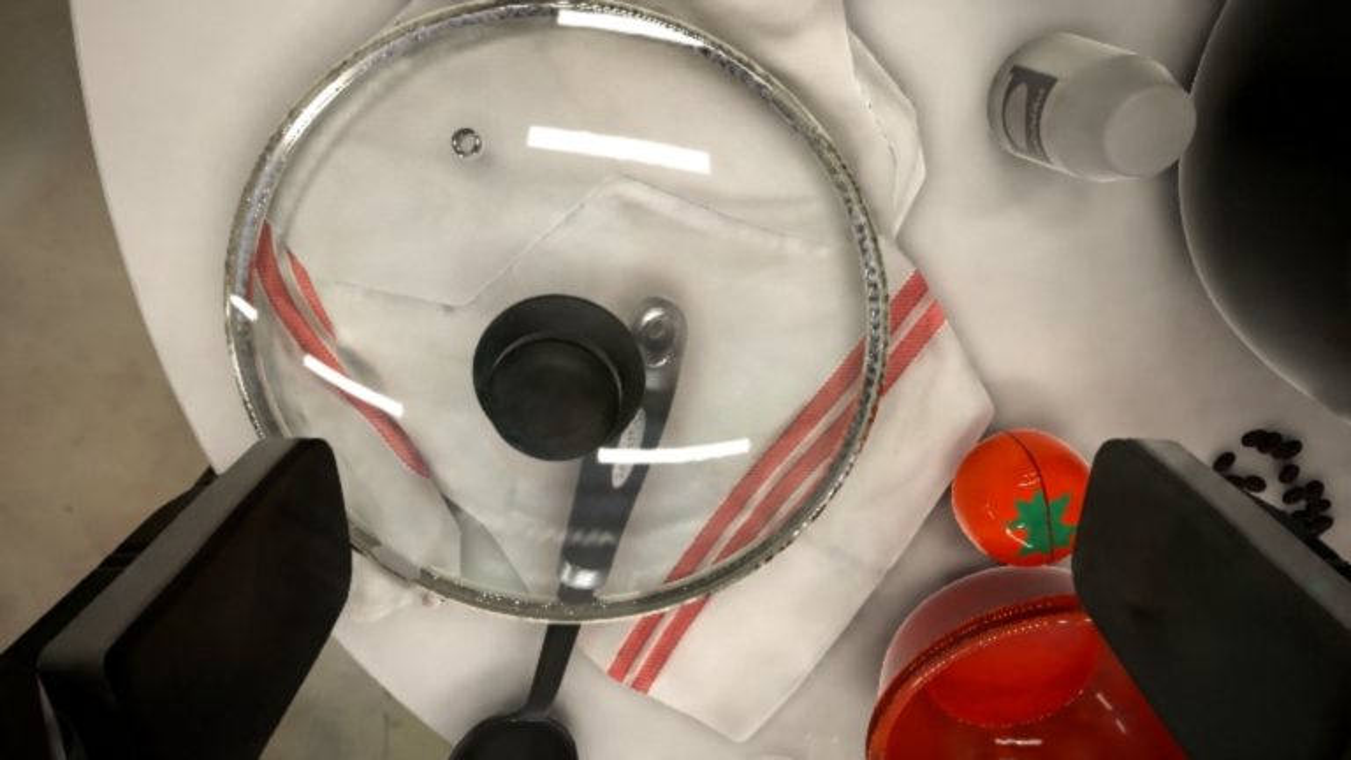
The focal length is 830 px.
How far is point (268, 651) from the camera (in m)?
0.08
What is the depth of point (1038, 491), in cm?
33.7
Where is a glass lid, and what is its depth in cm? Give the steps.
Location: (549, 289)
Edges: (223, 312), (889, 312)
Span in the image = 889 − 223 = 666 px
Physical span ≈ 24.2 cm
Depth = focal length × physical span ÷ span in the image = 830 × 24.2 ÷ 666 = 30.2 cm
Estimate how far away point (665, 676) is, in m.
0.42
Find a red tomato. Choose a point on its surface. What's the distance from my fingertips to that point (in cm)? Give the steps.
Where the fingertips would meet: at (708, 454), depth ≈ 10.8 cm
Red tomato: at (1005, 514), depth ≈ 34.1 cm
Ahead = object depth − fingertip depth = 34.1 − 10.8 = 23.3 cm
Right of the fingertips ≈ 13.2 cm
Down from the fingertips ≈ 4.6 cm
Distance = √(ahead² + right² + down²) = √(23.3² + 13.2² + 4.6²) = 27.2 cm
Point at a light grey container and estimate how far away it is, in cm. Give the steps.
Location: (1033, 113)
Edges: (1072, 175), (1112, 45)
Span in the image = √((1112 − 1072)² + (175 − 45)²) = 136 px
Physical span ≈ 4.1 cm
Depth = focal length × physical span ÷ span in the image = 830 × 4.1 ÷ 136 = 25.0 cm
